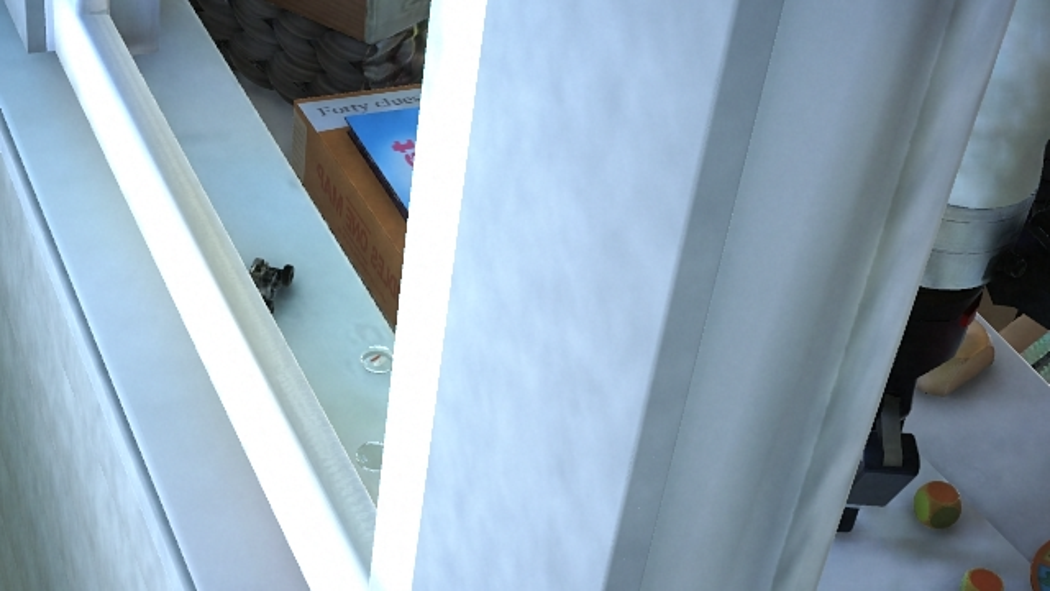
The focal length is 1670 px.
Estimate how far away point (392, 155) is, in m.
1.020
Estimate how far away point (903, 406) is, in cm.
80.2
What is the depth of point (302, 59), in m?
1.134
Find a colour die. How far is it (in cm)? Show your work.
Pixel: (939, 503)
Endpoints: (937, 481), (937, 528)
Span in pixels = 528 - 481 = 47 px
Physical span ≈ 2.5 cm
Distance = focal length * physical span / span in pixels = 1670 * 2.5 / 47 = 88.8 cm
